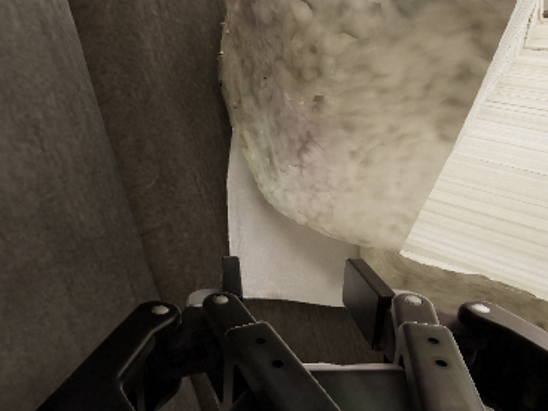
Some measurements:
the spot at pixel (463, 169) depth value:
30.9 centimetres
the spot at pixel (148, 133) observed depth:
24.0 centimetres
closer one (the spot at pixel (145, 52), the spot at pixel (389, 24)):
The spot at pixel (389, 24)
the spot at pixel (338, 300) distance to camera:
30.6 centimetres
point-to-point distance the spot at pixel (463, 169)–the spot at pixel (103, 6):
27.5 centimetres
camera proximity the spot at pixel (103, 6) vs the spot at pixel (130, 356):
The spot at pixel (130, 356)
